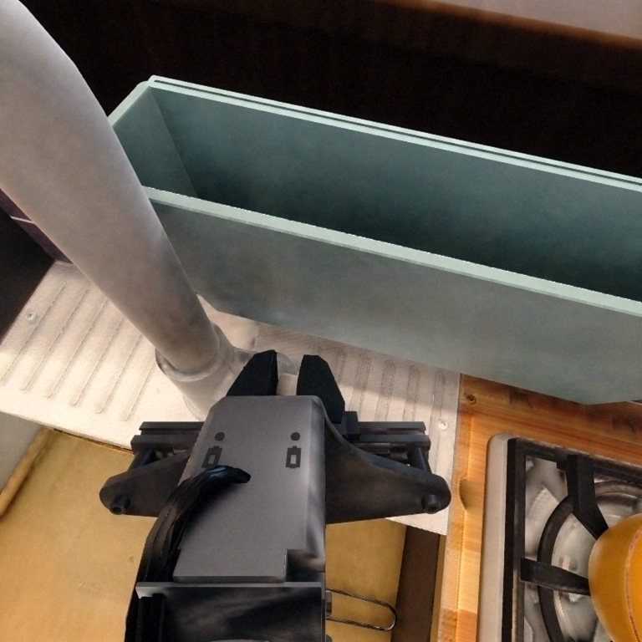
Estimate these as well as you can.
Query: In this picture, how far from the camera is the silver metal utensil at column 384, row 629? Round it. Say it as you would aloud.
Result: Twenty-five centimetres
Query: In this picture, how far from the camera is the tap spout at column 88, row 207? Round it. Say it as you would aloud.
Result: Eight centimetres
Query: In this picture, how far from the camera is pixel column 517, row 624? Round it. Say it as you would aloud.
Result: Eighteen centimetres
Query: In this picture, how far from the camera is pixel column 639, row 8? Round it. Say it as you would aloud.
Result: Twenty centimetres
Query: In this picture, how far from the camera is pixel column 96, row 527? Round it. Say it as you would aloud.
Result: Thirty centimetres
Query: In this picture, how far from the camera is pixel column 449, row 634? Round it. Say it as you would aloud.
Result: Twenty centimetres
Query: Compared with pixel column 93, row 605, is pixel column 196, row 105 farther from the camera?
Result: No
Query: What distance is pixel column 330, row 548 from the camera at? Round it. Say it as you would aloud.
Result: Twenty-nine centimetres
